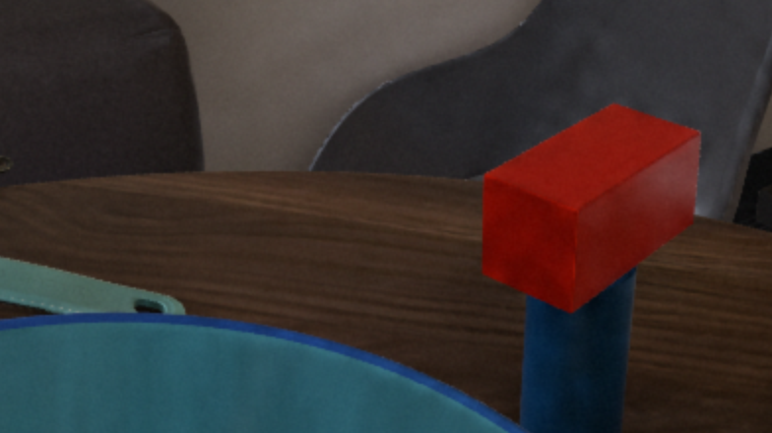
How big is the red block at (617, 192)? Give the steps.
Real size ~ 6.8 cm
Opposite edges: (482, 268), (698, 148)
Apparent size = sqrt((698 - 482)**2 + (268 - 148)**2) = 247 px
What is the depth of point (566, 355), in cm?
34.6
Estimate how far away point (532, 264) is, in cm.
32.8
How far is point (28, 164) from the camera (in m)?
1.36
